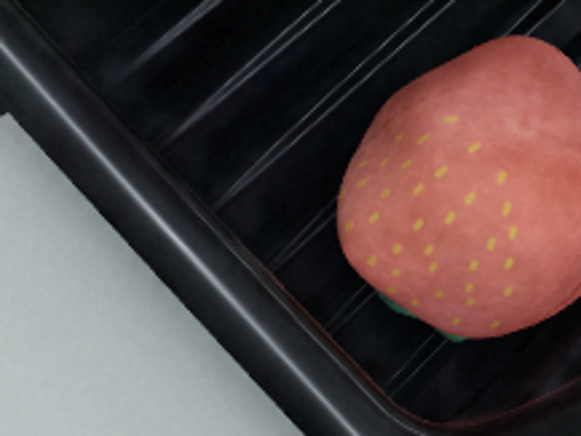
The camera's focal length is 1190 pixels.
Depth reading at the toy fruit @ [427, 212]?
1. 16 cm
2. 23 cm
2. 23 cm

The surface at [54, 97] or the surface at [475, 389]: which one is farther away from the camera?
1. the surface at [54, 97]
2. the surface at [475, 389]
2. the surface at [475, 389]

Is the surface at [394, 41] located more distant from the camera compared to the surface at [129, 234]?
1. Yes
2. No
1. Yes

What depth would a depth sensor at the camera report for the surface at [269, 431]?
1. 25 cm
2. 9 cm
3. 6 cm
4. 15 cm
1. 25 cm

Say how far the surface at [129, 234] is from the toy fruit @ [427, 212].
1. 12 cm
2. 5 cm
2. 5 cm

